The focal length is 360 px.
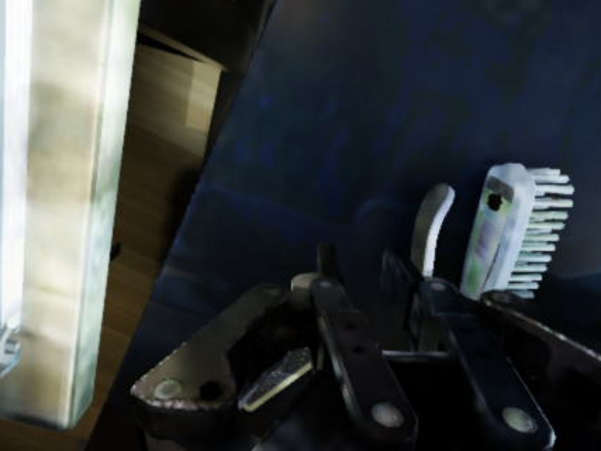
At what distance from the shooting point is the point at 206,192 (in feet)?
0.728

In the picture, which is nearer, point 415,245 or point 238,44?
point 415,245

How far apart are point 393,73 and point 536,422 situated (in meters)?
0.179

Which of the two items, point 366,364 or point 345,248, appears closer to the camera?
point 366,364

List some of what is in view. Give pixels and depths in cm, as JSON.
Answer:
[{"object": "scrub brush", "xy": [511, 231], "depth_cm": 18.8}]

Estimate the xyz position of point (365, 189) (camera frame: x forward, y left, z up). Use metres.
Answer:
(0.222, -0.039, 0.022)

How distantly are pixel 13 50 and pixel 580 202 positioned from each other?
0.306 m

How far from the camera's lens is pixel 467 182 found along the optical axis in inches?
8.68

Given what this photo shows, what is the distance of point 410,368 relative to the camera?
9.3cm

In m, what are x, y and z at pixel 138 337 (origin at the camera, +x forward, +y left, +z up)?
(0.256, 0.120, -0.082)

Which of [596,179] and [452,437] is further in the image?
[596,179]

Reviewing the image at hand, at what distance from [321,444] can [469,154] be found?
193mm

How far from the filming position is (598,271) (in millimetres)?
239

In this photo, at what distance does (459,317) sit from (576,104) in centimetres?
17.7

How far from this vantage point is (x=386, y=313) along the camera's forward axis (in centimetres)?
24.9

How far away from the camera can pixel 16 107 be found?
0.151m

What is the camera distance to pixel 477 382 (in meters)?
0.079

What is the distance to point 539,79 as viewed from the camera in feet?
0.665
